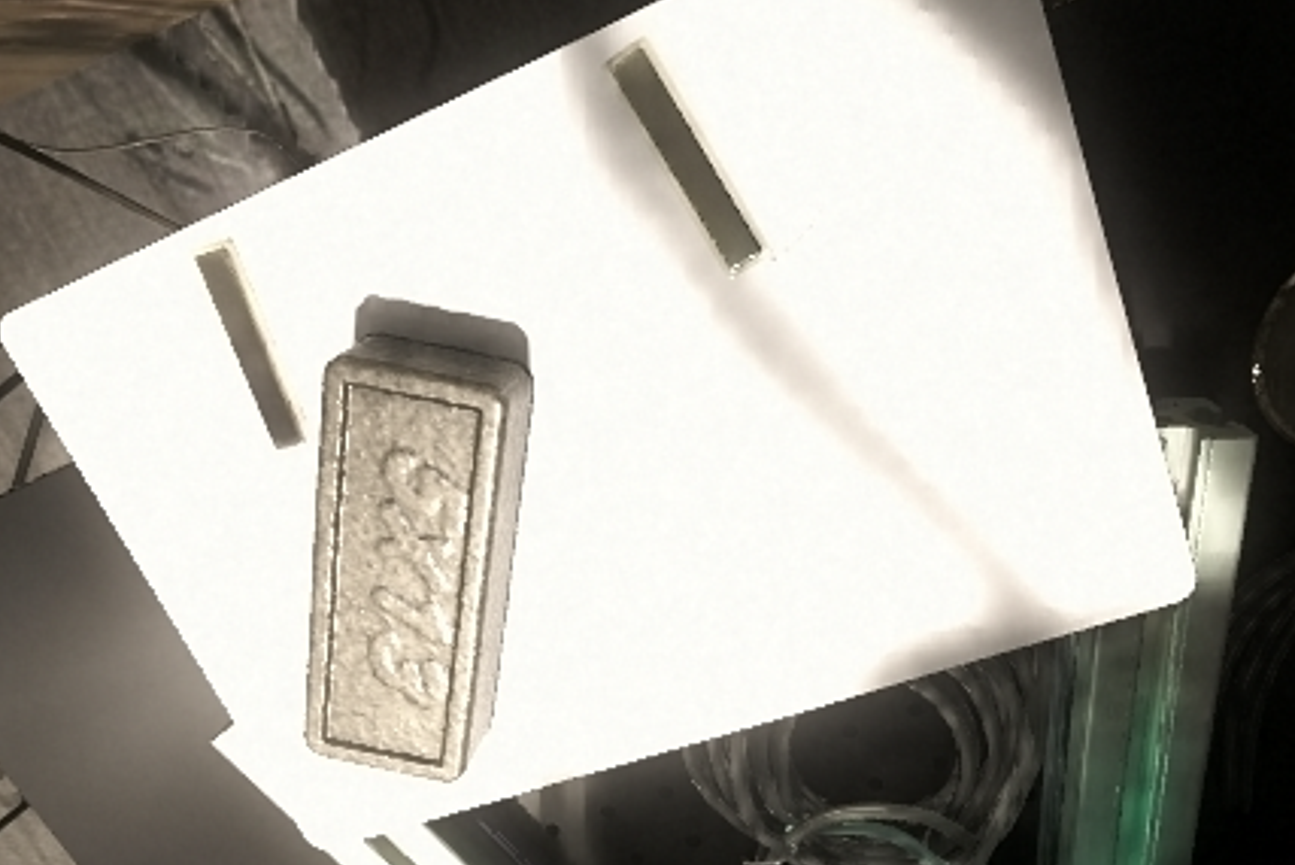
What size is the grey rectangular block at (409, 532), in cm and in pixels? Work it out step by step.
Physical size ~ 13.0 cm
Edge pixels: (380, 770), (433, 343)
Apparent size = sqrt((433 - 380)**2 + (770 - 343)**2) = 430 px
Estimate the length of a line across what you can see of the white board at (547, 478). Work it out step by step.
Physical size ~ 30.1 cm
Edge pixels: (191, 650), (1100, 212)
Apparent size = sqrt((1100 - 191)**2 + (650 - 212)**2) = 1009 px
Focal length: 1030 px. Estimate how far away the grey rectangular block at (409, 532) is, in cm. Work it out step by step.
Distance from the camera = focal length * physical size / apparent size = 1030 * 13.0 / 430 = 31.1 cm
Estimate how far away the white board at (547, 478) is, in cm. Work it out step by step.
Distance from the camera = focal length * physical size / apparent size = 1030 * 30.1 / 1009 = 30.7 cm
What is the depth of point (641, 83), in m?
0.257
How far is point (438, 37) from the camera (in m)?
1.004
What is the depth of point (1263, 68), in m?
0.292
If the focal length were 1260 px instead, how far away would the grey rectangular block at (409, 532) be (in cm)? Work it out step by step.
Distance from the camera = focal length * physical size / apparent size = 1260 * 13.0 / 430 = 38.1 cm
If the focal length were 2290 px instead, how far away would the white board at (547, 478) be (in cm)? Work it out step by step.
Distance from the camera = focal length * physical size / apparent size = 2290 * 30.1 / 1009 = 68.3 cm
